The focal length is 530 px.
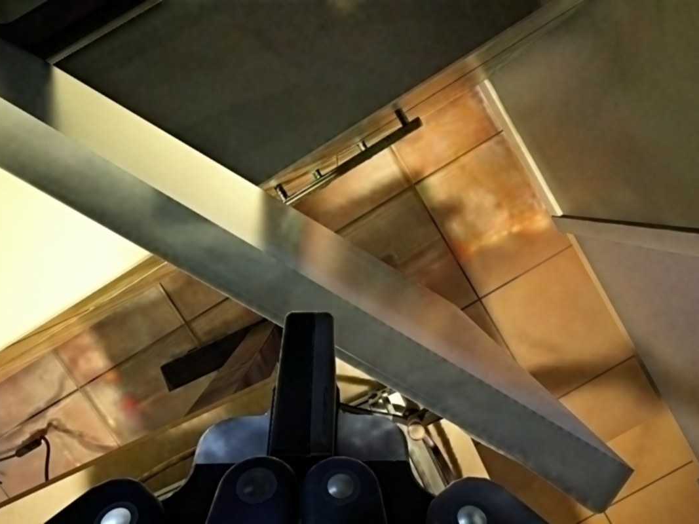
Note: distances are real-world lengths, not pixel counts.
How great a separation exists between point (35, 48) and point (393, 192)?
3.400 ft

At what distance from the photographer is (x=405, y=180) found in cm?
139.7

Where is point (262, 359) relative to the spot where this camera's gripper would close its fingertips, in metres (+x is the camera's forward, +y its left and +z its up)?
(0.852, 0.153, -0.162)

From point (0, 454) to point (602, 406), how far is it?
169.5 cm

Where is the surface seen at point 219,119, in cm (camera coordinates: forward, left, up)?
(46.7, 11.5, 12.6)

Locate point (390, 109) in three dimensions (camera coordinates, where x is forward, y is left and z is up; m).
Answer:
(0.547, -0.042, 0.158)

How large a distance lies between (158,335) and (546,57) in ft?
3.78

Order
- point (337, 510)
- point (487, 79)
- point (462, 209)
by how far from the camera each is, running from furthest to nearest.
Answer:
point (462, 209)
point (487, 79)
point (337, 510)

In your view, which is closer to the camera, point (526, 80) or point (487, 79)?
point (526, 80)

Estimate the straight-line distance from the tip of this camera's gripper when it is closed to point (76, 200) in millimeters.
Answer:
105

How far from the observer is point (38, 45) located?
17.15 inches

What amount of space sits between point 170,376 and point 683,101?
3.963 ft

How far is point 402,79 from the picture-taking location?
466 mm

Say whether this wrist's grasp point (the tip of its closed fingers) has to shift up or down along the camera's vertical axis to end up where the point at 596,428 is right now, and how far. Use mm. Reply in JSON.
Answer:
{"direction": "down", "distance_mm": 447}

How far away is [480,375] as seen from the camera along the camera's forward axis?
192mm

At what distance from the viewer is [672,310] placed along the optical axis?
1135 mm

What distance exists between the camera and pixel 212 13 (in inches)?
17.94

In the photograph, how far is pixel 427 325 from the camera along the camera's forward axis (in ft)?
0.79

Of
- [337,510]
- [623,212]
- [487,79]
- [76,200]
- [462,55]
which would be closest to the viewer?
[337,510]

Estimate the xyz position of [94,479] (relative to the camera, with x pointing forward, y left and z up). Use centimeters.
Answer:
(67.1, 32.8, -27.9)

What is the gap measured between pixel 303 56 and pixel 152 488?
558mm

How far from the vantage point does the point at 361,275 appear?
0.28 meters

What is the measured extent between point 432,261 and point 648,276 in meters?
0.50

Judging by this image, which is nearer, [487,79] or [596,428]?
[487,79]

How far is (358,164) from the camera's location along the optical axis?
61.0 cm

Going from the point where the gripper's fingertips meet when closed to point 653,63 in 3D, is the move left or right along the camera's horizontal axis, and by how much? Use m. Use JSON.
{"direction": "right", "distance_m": 0.423}

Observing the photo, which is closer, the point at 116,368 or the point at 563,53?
the point at 563,53
